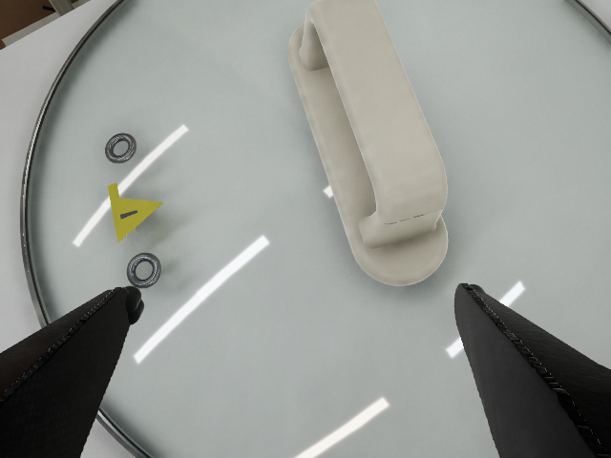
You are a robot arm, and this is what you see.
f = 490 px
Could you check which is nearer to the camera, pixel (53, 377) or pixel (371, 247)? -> Pixel (53, 377)
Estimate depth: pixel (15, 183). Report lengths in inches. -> Around 8.4 inches
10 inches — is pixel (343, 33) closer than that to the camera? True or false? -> True
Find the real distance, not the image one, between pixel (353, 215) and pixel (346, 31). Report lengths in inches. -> Around 2.4 inches
